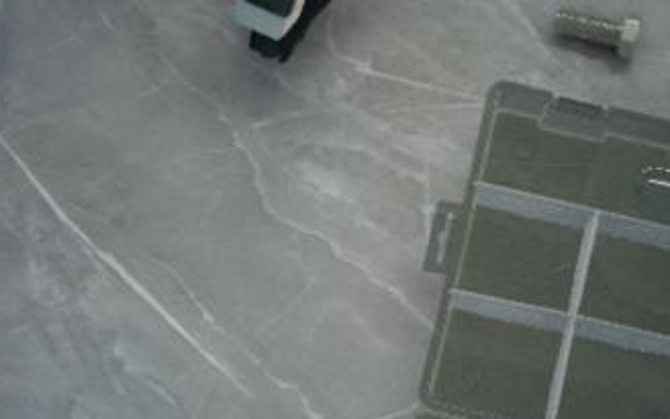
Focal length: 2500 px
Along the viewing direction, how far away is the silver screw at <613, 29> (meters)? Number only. 1.52
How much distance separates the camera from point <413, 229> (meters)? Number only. 1.51
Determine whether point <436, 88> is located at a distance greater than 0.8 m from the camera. yes
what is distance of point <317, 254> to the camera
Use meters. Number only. 1.51
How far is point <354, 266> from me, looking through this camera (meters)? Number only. 1.51
